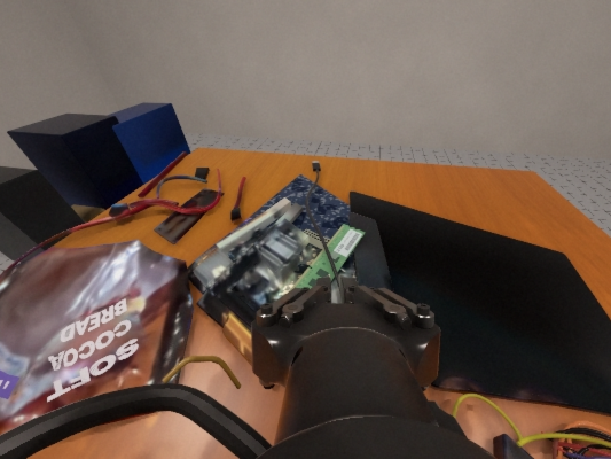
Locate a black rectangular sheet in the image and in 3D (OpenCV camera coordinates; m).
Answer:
(476, 288), at (0.179, 0.062, 0.232)

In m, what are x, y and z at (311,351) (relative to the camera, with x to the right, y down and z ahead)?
(0.003, 0.043, 0.082)

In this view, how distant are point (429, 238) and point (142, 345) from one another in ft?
1.04

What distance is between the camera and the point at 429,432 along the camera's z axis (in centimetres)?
3.9

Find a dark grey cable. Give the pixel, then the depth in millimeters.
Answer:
(315,163), 470 millimeters

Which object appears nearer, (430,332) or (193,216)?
(430,332)

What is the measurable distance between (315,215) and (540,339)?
26.9cm

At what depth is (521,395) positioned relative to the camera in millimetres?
163

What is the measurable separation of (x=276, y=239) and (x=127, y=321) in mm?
155

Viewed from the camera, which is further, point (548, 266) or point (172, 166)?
point (172, 166)

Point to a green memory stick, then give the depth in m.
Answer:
[344, 247], 0.269 m

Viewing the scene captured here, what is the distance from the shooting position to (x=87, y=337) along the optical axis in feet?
0.62

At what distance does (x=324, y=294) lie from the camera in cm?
15.6

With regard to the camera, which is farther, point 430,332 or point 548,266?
point 548,266

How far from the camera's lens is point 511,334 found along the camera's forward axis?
19.5 centimetres

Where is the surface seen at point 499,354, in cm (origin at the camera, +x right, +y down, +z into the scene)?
(16.2, 10.4, 18.4)

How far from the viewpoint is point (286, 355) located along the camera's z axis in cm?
9.9

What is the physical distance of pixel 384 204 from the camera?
34.9cm

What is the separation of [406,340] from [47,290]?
0.30m

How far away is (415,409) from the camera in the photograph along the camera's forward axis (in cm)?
5.6
